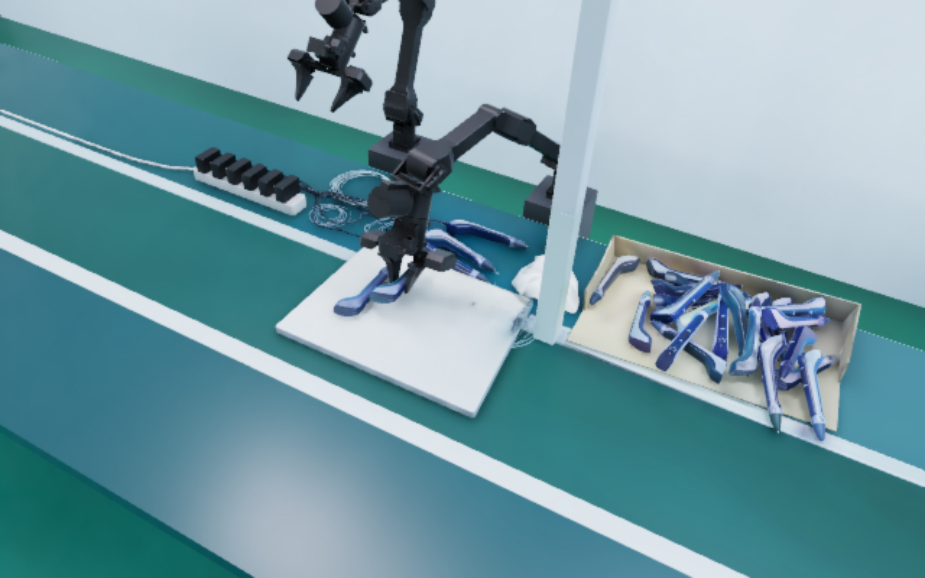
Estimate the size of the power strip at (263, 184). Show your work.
Physical span ≈ 29.5 cm
Opposite edges: (195, 158), (306, 200)
Span in the image = √((306 − 195)² + (200 − 158)²) = 119 px
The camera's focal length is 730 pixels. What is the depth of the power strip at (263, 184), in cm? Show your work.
Depth = focal length × physical span ÷ span in the image = 730 × 29.5 ÷ 119 = 181.0 cm
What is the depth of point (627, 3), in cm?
262.7
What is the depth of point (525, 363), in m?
1.371
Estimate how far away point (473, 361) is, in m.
1.344
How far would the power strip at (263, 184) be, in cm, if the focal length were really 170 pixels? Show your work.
Depth = focal length × physical span ÷ span in the image = 170 × 29.5 ÷ 119 = 42.1 cm
